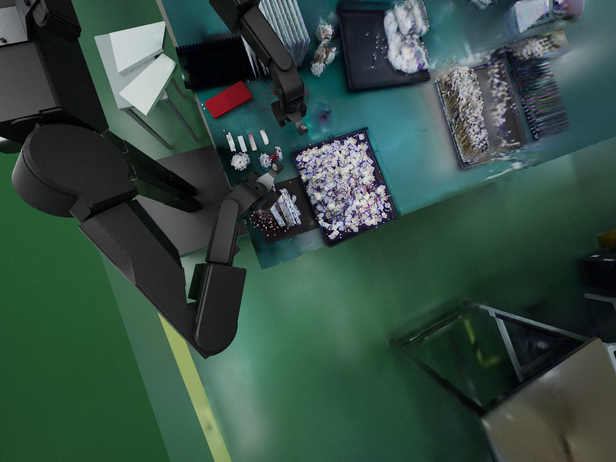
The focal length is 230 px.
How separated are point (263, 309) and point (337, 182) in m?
1.174

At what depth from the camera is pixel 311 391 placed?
171.6 cm

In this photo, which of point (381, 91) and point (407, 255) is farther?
point (407, 255)

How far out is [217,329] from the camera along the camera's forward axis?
1.487ft

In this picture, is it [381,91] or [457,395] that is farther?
[457,395]

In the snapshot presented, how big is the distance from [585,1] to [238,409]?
10.287 ft

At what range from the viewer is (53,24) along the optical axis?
30.7cm

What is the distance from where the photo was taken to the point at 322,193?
2.955 ft

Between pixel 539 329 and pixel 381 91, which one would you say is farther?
pixel 539 329

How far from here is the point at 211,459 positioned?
5.236 feet

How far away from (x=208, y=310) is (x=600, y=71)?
206.7cm

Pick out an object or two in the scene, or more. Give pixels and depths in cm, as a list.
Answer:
- dark tray [360,46]: 98.1 cm
- whitish oval lobe [417,9]: 94.3 cm

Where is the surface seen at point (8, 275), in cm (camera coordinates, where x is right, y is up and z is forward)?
(-192.2, -28.9, 148.1)

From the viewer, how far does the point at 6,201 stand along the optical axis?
4.918ft

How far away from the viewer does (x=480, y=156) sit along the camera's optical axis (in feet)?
3.404

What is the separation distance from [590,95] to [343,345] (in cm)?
202.7

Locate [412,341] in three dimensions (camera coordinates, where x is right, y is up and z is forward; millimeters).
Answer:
(773, -819, 1709)

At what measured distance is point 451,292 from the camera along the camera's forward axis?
1919mm
